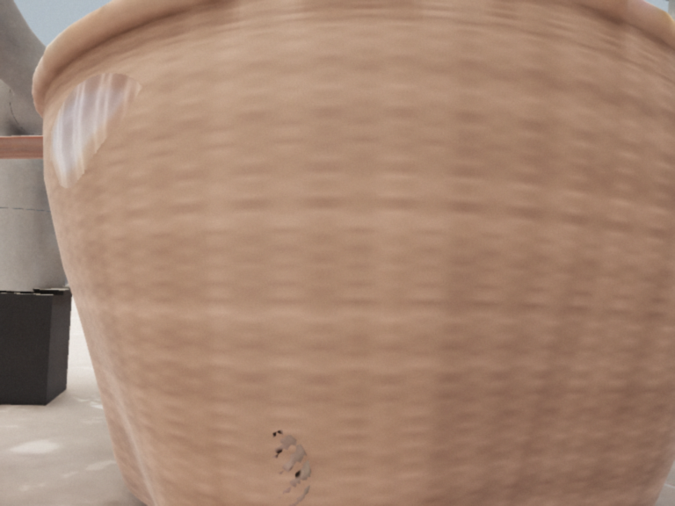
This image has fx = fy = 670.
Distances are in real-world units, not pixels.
The estimated distance from the spot at pixel <470, 489> to the spot at pixel <268, 408> is 0.166 m.
The spot at pixel <268, 408> lies at roughly 0.423 m from the camera.
From the viewpoint of this photo, the spot at pixel <141, 414> is 0.492 m away.
The camera depth at the spot at pixel <470, 489> is 0.478 m.
The spot at pixel <456, 198> sits 0.420 m from the camera.
